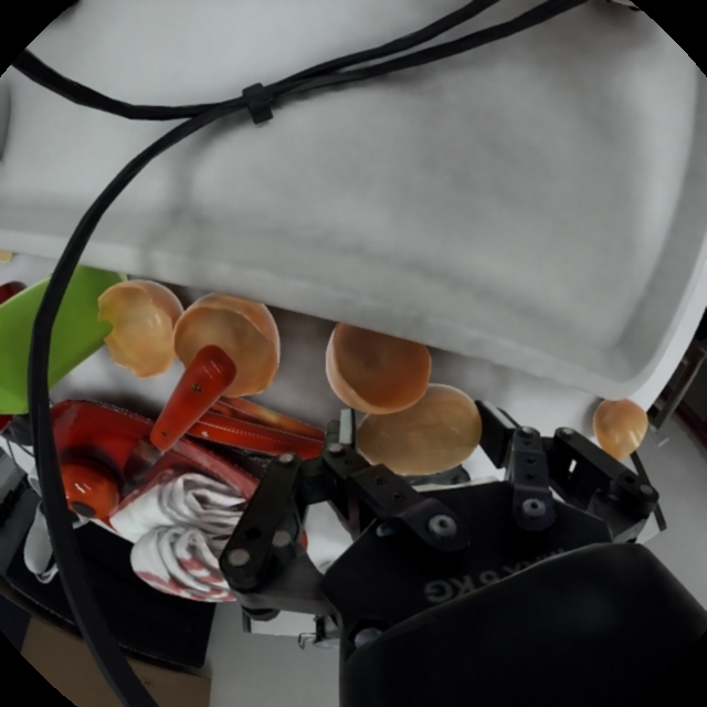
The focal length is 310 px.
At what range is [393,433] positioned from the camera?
0.437 ft

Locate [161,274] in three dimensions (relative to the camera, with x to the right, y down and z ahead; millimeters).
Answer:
(-72, -30, 98)

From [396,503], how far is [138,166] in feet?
0.420

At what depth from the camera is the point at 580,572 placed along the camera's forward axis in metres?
0.027

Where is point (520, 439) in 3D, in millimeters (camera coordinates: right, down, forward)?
(68, 35, 110)

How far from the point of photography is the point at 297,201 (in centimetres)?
11.1

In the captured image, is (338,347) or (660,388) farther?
(660,388)

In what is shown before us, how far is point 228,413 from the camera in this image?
0.512 ft

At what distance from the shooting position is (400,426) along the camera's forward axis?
0.133 m

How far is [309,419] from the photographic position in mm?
174

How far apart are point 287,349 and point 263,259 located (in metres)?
0.056

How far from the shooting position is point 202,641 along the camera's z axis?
539 mm

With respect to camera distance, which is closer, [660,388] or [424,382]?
[424,382]

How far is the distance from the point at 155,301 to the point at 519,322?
0.506ft

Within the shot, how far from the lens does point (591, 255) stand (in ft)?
0.394

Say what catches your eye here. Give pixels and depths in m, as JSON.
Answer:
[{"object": "red-handled knife", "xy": [209, 366], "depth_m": 0.096}, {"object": "eggshell", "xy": [141, 317], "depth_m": 0.130}]

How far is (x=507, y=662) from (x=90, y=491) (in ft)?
0.918

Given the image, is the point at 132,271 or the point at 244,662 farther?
the point at 244,662
